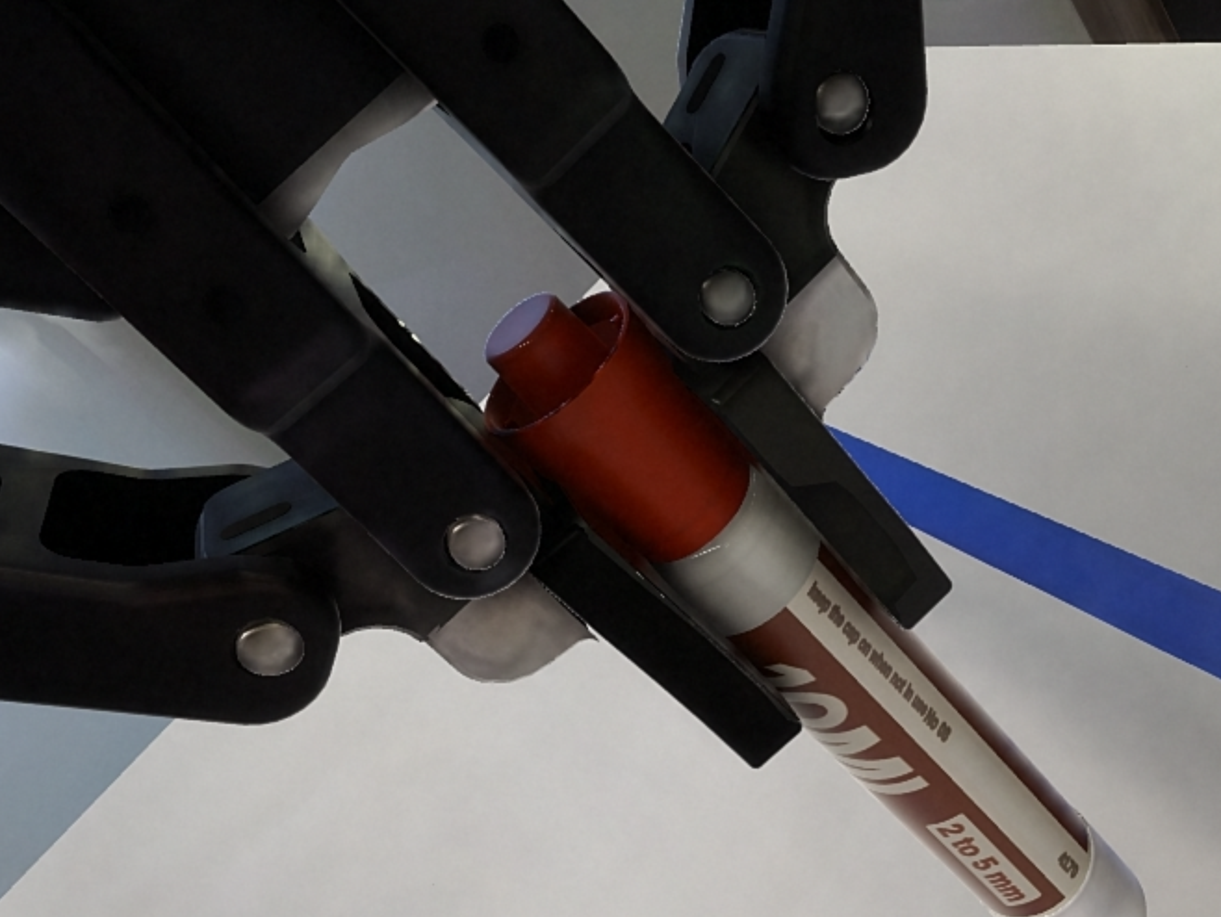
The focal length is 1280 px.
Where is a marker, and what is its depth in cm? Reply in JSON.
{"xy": [769, 561], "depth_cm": 13.0}
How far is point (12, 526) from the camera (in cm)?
10.5
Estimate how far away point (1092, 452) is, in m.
0.430
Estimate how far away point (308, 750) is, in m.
0.589
